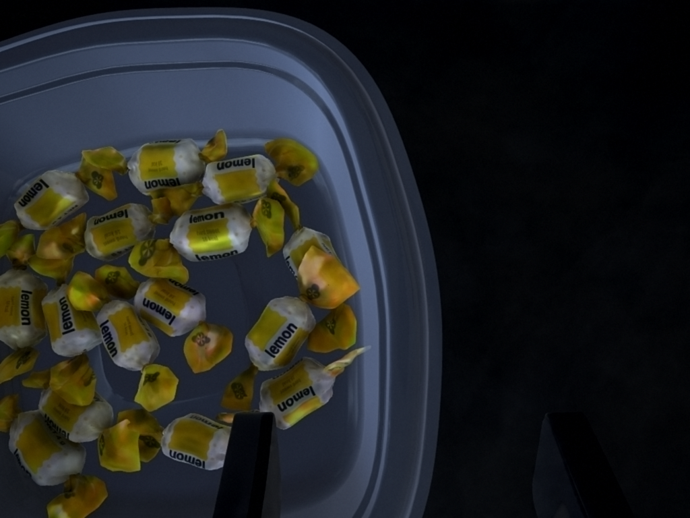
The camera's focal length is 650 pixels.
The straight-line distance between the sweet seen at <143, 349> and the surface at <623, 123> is 17.6 cm.
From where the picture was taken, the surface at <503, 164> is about 21.9 cm away.
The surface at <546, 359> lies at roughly 20.8 cm from the camera.
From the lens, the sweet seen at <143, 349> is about 21.2 cm away.
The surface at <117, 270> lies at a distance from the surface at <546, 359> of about 14.7 cm.
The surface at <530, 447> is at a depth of 20.4 cm.
